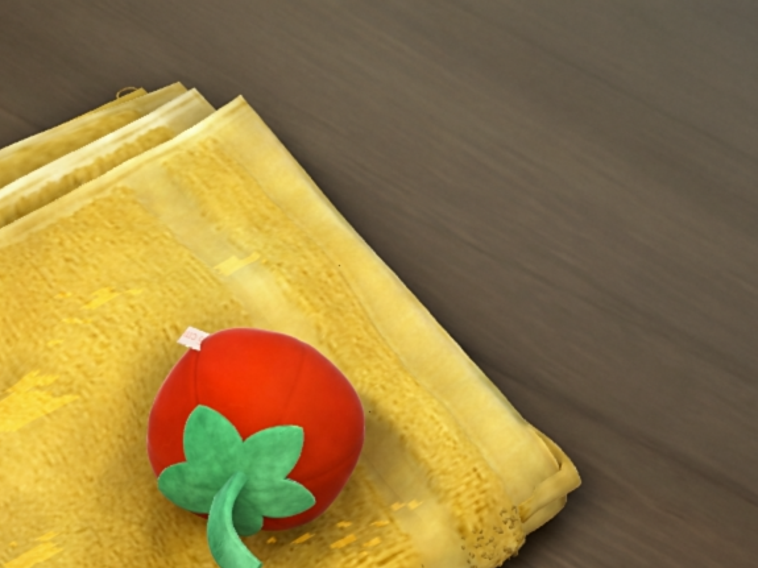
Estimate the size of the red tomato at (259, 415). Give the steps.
Real span: about 5.4 cm
Opposite edges: (172, 503), (321, 354)
Span in pixels = sqrt((321 - 172)^2 + (503 - 354)^2) = 211 px
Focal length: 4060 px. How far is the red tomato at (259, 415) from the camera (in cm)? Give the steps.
Depth = focal length * real span / span in pixels = 4060 * 5.4 / 211 = 103.9 cm
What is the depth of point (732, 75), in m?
1.159
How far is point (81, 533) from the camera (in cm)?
105.1
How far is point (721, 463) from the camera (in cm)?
109.3
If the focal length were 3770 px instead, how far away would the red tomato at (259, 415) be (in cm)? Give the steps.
Depth = focal length * real span / span in pixels = 3770 * 5.4 / 211 = 96.5 cm
